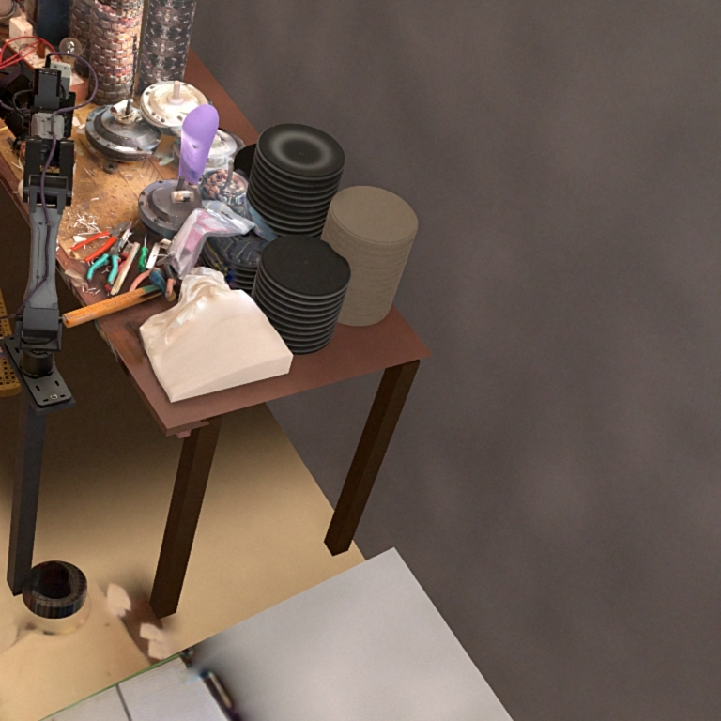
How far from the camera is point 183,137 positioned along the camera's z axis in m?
2.954

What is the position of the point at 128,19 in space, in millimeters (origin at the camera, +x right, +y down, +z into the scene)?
(-564, -829, 3082)

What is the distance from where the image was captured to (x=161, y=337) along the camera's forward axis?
2.667 meters

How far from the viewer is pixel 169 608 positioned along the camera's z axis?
122.21 inches

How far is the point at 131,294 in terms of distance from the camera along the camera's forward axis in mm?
2750

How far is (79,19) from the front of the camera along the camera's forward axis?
321.5 cm

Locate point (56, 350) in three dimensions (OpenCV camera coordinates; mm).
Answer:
(-597, -19, 2494)

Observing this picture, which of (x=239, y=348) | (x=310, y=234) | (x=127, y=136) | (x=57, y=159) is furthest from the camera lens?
(x=127, y=136)

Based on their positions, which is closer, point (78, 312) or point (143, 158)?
point (78, 312)

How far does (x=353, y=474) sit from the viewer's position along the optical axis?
3177 millimetres

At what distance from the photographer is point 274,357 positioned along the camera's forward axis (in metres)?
2.675

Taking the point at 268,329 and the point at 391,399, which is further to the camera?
the point at 391,399

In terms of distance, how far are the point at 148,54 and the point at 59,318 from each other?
1.030 meters

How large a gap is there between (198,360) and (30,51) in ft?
3.736

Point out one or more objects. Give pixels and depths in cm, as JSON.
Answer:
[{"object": "grey fan motor", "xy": [133, 138], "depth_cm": 307.9}, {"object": "cream plastic bag", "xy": [226, 352], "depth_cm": 264.5}, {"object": "hammer", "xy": [158, 279], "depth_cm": 279.7}]

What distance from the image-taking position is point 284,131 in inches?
111.79

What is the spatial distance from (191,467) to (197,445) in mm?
73

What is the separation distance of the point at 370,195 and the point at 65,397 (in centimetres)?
81.7
